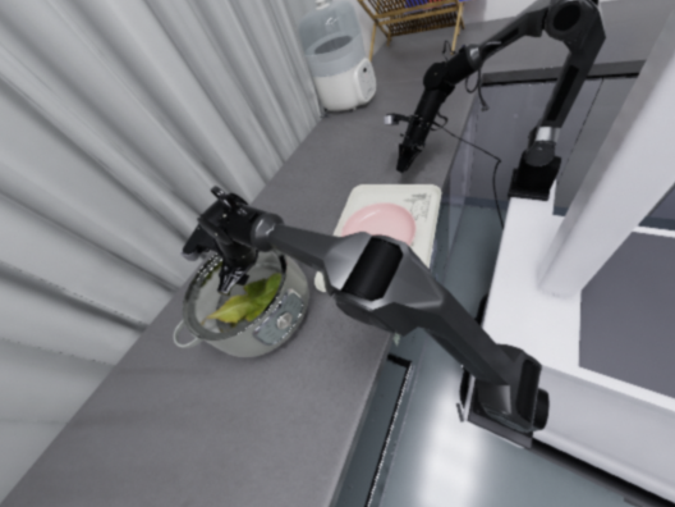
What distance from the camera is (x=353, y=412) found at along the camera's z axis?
0.496 metres

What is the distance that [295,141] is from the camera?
1.103 m

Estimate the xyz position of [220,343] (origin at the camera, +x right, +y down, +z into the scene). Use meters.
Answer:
(-0.222, 0.171, 0.532)

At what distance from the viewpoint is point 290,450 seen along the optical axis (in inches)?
19.55

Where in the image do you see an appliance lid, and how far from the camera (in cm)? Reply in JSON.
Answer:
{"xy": [341, 26], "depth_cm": 90.9}

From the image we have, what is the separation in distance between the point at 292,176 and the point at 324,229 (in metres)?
0.338

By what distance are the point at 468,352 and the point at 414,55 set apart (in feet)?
5.071

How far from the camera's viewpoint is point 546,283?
1.769 feet

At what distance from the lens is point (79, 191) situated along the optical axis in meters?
0.597

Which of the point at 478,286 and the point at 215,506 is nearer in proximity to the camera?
the point at 215,506

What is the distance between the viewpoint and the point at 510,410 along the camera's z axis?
1.107ft

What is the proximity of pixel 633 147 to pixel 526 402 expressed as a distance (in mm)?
345

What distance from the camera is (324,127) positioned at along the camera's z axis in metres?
1.146

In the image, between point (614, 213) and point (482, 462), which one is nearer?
point (614, 213)

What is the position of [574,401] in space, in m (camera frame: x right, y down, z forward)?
(0.556, 0.342, 0.597)

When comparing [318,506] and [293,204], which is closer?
[318,506]

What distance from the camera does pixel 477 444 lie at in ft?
3.418

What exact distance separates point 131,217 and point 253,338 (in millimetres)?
461
